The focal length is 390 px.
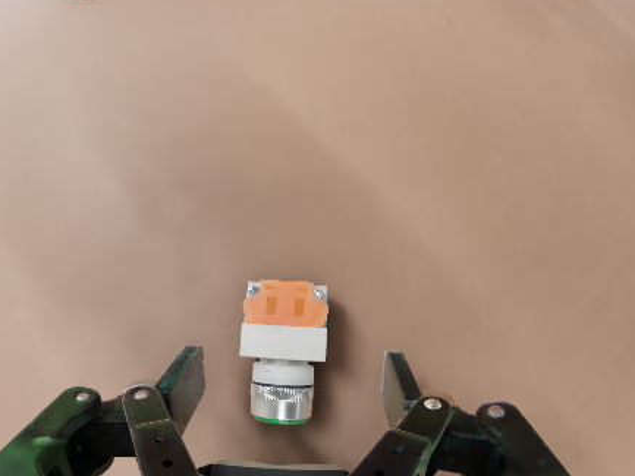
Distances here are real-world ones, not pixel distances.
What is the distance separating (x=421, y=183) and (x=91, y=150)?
0.671 feet

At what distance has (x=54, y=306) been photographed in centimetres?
18.9

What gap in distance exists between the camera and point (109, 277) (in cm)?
19.5

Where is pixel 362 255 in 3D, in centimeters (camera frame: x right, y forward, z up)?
(2.4, 20.2, -0.9)

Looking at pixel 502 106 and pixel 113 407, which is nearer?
pixel 113 407

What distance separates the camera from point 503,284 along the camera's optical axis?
0.199 meters

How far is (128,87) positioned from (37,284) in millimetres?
143

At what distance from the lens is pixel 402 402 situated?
0.374 feet

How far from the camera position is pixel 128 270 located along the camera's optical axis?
0.196 metres

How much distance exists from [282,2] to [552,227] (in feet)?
0.799

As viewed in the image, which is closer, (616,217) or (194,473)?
(194,473)

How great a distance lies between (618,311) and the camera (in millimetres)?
195

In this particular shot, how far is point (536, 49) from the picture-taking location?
0.253 m

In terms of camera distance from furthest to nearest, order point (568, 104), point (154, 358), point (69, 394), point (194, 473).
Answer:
point (568, 104) → point (154, 358) → point (69, 394) → point (194, 473)

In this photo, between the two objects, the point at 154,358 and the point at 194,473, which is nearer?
the point at 194,473

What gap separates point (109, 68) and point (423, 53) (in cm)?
22.3

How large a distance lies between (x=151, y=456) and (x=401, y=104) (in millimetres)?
224

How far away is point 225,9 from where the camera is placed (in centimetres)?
25.3

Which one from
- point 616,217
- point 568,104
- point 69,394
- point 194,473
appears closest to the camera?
point 194,473

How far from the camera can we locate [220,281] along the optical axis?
19.6cm

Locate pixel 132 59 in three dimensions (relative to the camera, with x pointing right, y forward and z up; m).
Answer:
(-0.131, 0.239, 0.129)

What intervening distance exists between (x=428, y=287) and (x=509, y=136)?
11.6 cm

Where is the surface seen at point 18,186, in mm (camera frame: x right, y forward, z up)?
(-202, 210, 36)
